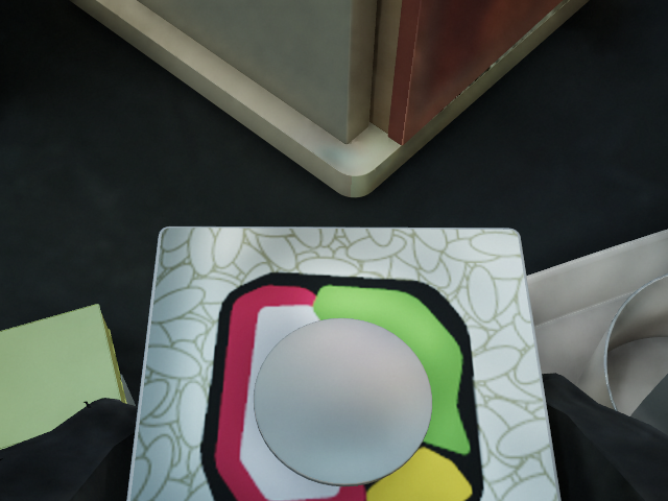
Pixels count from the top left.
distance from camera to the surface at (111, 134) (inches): 10.1
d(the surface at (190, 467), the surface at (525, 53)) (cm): 22.8
